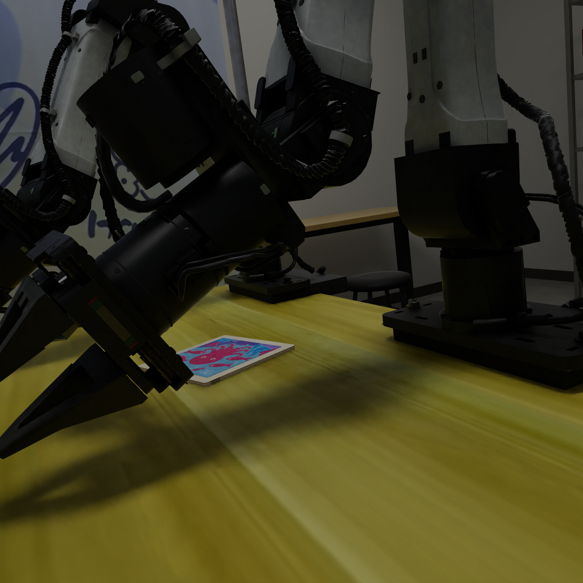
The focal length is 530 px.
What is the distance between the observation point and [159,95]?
0.906 ft

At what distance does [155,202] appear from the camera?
12.93 inches

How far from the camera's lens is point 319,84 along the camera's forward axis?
290mm

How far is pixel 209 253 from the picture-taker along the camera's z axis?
1.001ft

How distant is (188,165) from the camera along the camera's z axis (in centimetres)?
29.6

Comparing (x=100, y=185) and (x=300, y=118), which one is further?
(x=100, y=185)

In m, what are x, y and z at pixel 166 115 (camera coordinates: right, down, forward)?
(-0.066, -0.093, 0.278)

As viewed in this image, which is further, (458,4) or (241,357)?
(241,357)

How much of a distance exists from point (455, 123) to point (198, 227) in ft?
0.632

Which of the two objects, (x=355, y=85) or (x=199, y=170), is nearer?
(x=355, y=85)

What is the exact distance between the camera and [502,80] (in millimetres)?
413

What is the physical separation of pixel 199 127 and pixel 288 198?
0.071 m

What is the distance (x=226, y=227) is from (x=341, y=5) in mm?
155

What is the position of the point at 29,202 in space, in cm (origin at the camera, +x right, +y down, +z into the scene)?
(-28.1, -9.6, 56.4)

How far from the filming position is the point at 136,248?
28.5 centimetres

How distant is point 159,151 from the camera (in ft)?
0.927

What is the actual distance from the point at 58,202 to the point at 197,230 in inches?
12.43
